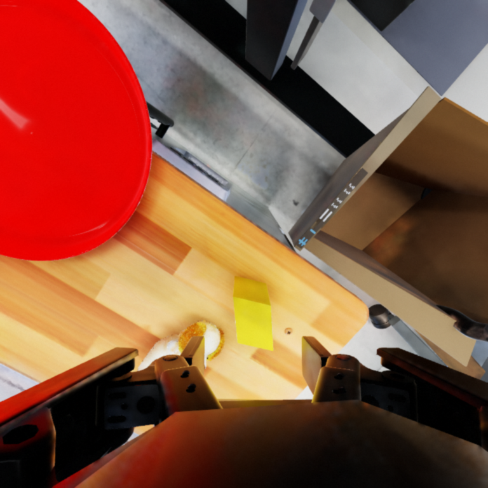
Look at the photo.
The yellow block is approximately 1.1 inches in width.
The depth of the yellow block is 7.9 inches.
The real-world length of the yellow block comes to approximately 2.1 inches.
